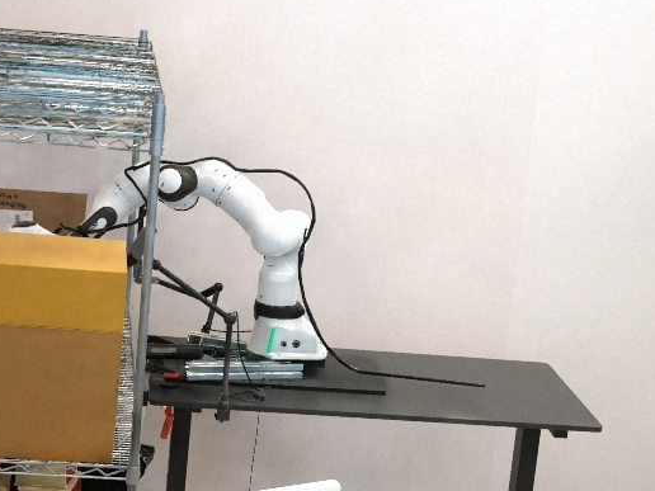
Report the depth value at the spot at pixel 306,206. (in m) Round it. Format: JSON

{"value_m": 5.4}

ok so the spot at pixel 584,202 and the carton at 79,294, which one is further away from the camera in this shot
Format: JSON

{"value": "spot at pixel 584,202"}

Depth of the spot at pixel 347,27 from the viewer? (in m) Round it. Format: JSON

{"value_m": 5.3}

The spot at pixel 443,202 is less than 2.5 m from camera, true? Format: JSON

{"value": false}

